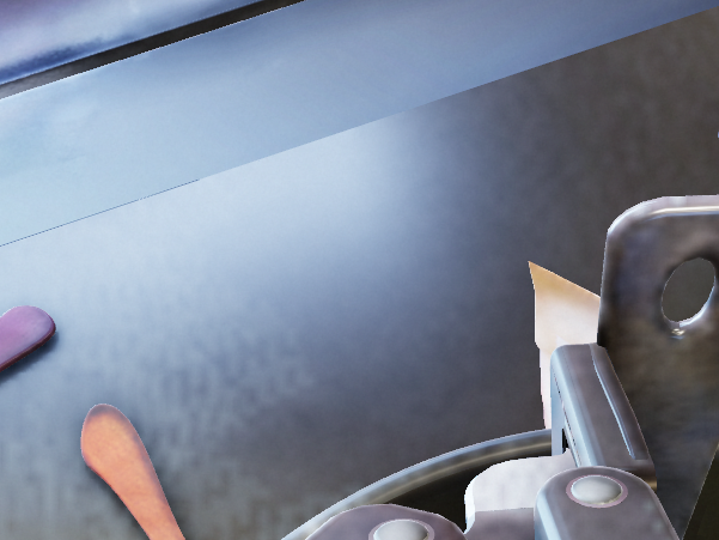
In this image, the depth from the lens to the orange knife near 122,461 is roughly 61.7 cm.
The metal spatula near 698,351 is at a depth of 16.3 cm.
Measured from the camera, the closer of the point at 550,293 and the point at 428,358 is the point at 550,293.
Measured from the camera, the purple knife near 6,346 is 64.8 cm away.
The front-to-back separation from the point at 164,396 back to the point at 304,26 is 50.5 cm.
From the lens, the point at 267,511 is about 60.9 cm away.
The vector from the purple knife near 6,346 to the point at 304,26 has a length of 56.5 cm.
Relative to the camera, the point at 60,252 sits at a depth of 68.0 cm.
